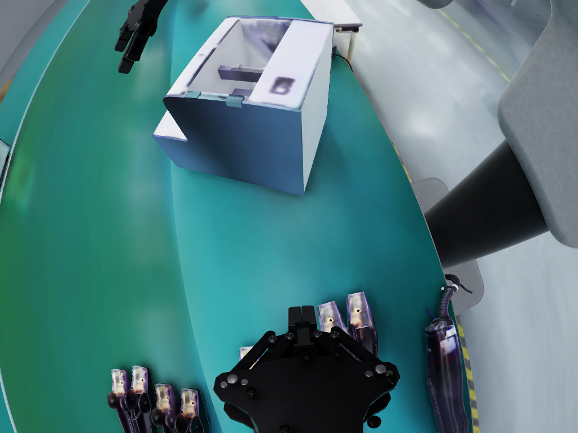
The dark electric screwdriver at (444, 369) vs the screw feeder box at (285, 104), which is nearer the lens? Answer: the screw feeder box
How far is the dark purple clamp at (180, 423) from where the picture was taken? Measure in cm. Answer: around 21.4 cm
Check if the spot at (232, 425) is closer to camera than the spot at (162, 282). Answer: yes
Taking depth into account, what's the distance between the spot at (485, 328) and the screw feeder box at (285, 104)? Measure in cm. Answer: around 125.9 cm
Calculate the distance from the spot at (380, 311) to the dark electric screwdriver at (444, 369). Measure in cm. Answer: around 9.8 cm
